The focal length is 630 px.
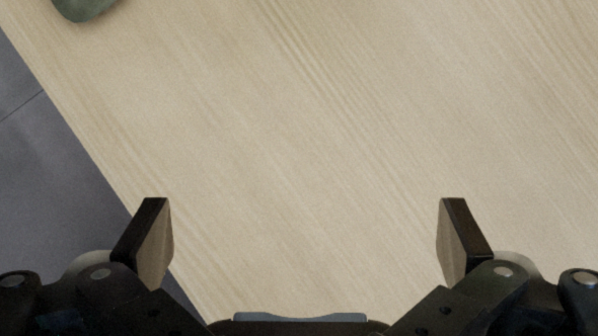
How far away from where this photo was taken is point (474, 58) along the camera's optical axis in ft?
1.282

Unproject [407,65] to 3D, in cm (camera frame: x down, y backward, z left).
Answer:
(-6.5, -39.1, -6.9)

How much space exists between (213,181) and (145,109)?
6.2cm

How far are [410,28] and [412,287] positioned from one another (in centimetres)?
16.3

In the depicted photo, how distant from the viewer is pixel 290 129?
1.285ft

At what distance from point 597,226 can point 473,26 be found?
14.7 cm

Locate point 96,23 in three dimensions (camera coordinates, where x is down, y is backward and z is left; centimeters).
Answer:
(-9.1, -39.6, 12.7)

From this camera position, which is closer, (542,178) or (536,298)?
(536,298)

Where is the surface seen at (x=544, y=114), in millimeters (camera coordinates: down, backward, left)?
(-34, -389, -155)

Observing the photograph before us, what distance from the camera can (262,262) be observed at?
390mm

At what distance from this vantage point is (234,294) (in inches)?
15.35

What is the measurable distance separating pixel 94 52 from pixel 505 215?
0.277 metres

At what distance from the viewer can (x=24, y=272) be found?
0.155 meters

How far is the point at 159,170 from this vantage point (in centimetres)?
39.3

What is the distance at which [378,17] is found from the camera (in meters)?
0.392

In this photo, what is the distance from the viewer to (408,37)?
392 mm

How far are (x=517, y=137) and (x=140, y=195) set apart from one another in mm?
239

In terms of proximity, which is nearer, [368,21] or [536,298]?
[536,298]

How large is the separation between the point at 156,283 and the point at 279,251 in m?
0.209

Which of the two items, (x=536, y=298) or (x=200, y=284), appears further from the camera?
(x=200, y=284)

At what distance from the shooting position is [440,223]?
193 millimetres
